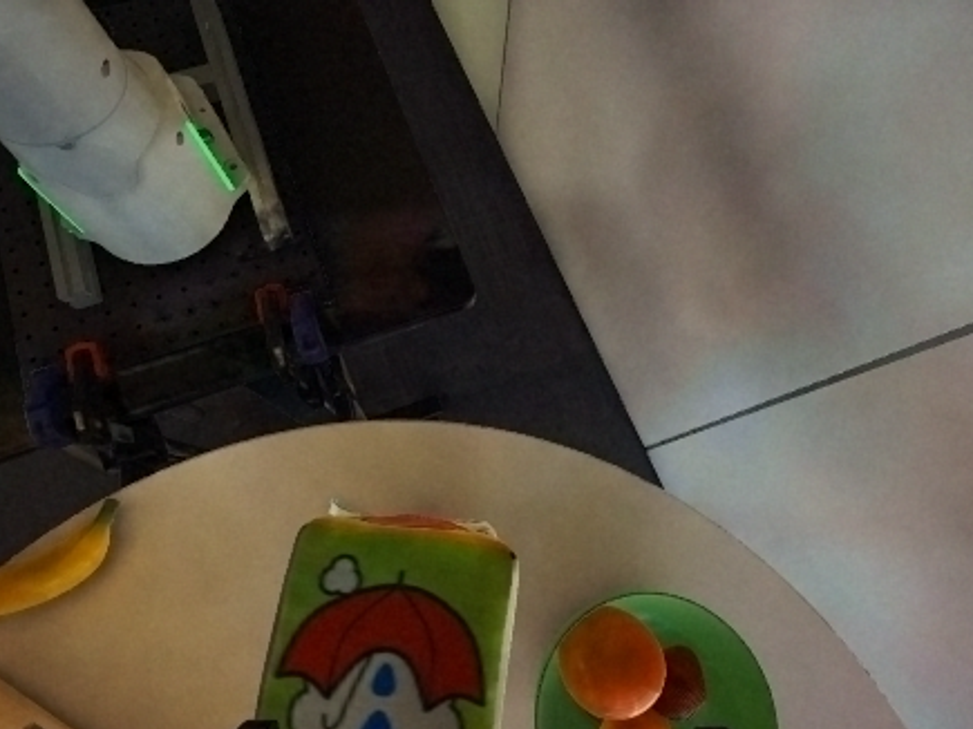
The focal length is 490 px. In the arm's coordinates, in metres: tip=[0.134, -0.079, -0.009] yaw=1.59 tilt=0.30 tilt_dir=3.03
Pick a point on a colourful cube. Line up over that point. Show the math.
Colourful cube: pixel (385, 694)
Where the gripper would land: (477, 661)
Error right in the picture ≈ -0.030 m
Error up in the picture ≈ -0.008 m
Picture right, in the arm's axes = (cos(yaw), sin(yaw)) = (cos(1.59), sin(1.59)) = (-0.019, 1.000)
Picture up, in the arm's axes = (-sin(yaw), cos(yaw)) = (-1.000, -0.019)
Move = error right × picture right + error up × picture up = -0.030 × (-0.019, 1.000) + (-0.008) × (-1.000, -0.019) = (0.009, -0.030) m
New position = tip + move = (0.134, -0.079) + (0.009, -0.030) = (0.143, -0.109) m
Length of the move = √(0.009² + (-0.030)²) = 0.031 m
Lined up to begin with (within 0.02 m)? 0.031 ≥ 0.02, so no
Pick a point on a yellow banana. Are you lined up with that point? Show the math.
Yellow banana: pixel (32, 584)
Where the gripper would land: (477, 661)
Error right in the picture ≈ -0.307 m
Error up in the picture ≈ 0.000 m
Picture right, in the arm's axes = (cos(yaw), sin(yaw)) = (cos(1.59), sin(1.59)) = (-0.019, 1.000)
Picture up, in the arm's axes = (-sin(yaw), cos(yaw)) = (-1.000, -0.019)
Move = error right × picture right + error up × picture up = -0.307 × (-0.019, 1.000) + 0.000 × (-1.000, -0.019) = (0.006, -0.307) m
New position = tip + move = (0.134, -0.079) + (0.006, -0.307) = (0.140, -0.386) m
Length of the move = √(0.006² + (-0.307)²) = 0.307 m
Lined up (within 0.02 m)? 0.307 ≥ 0.02, so no
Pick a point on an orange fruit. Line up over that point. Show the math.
Orange fruit: pixel (631, 660)
Where the gripper would land: (477, 661)
Error right in the picture ≈ 0.106 m
Error up in the picture ≈ -0.041 m
Picture right, in the arm's axes = (cos(yaw), sin(yaw)) = (cos(1.59), sin(1.59)) = (-0.019, 1.000)
Picture up, in the arm's axes = (-sin(yaw), cos(yaw)) = (-1.000, -0.019)
Move = error right × picture right + error up × picture up = 0.106 × (-0.019, 1.000) + (-0.041) × (-1.000, -0.019) = (0.039, 0.107) m
New position = tip + move = (0.134, -0.079) + (0.039, 0.107) = (0.173, 0.028) m
Length of the move = √(0.039² + 0.107²) = 0.114 m
Lined up to begin with (within 0.02 m)? 0.114 ≥ 0.02, so no
